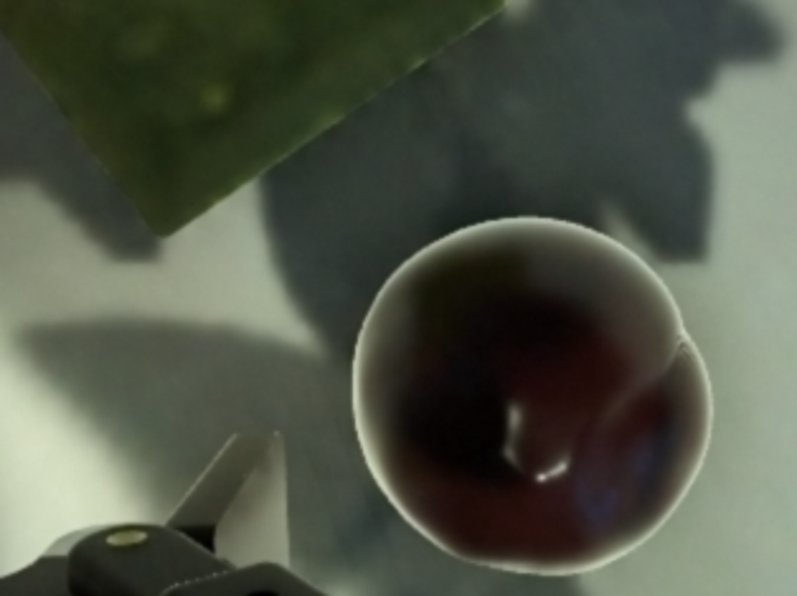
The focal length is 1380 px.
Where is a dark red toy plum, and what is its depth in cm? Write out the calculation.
Pixel: (519, 414)
Endpoints: (447, 236), (610, 562)
Span in pixels = sqrt((610 - 447)^2 + (562 - 236)^2) = 364 px
Real span ≈ 5.2 cm
Depth = focal length * real span / span in pixels = 1380 * 5.2 / 364 = 19.7 cm
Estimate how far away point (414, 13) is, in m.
0.168
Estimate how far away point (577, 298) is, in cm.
18.6
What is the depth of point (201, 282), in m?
0.230
